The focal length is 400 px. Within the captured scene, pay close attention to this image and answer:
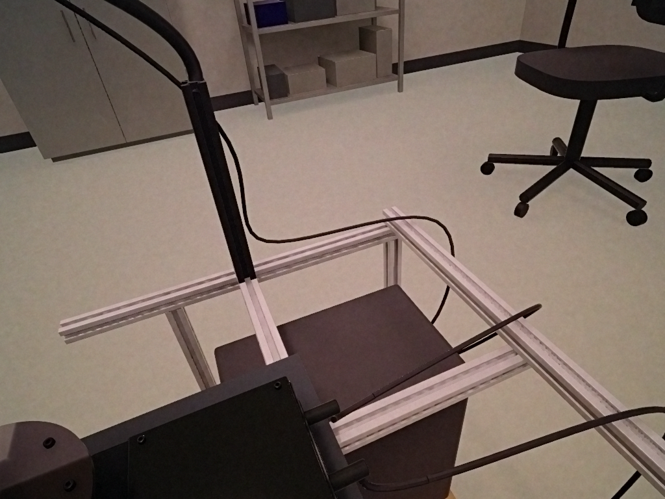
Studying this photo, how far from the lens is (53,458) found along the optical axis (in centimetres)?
18.2

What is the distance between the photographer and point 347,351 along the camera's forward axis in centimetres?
44.7

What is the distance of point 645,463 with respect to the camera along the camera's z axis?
0.27 m

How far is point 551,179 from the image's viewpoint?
4.834ft

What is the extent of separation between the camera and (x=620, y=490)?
362mm

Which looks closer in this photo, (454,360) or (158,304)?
(454,360)

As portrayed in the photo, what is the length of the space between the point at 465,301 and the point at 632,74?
48.17 inches

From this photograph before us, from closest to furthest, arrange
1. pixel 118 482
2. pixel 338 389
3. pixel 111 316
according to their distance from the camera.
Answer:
pixel 118 482
pixel 338 389
pixel 111 316

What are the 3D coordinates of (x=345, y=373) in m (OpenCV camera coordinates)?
(0.014, 0.133, 0.423)

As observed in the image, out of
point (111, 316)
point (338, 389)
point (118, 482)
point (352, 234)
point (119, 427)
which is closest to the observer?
point (118, 482)

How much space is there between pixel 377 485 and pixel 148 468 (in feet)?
0.41

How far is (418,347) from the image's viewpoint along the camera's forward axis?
44.3 centimetres

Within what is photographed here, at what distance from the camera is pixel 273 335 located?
371mm

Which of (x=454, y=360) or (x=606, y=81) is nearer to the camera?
(x=454, y=360)

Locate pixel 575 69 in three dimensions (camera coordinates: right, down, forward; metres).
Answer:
(0.783, -0.581, 1.279)

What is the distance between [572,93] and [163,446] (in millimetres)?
1410

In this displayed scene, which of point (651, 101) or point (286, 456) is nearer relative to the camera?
point (286, 456)

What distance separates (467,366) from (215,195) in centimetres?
27.7

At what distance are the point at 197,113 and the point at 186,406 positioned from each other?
0.765ft

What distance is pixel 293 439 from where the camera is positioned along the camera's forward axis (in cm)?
21.4

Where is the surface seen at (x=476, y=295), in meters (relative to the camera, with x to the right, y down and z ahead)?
(0.142, 0.045, 0.391)

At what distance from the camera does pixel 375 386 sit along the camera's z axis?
0.41 m

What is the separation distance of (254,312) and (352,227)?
161 mm
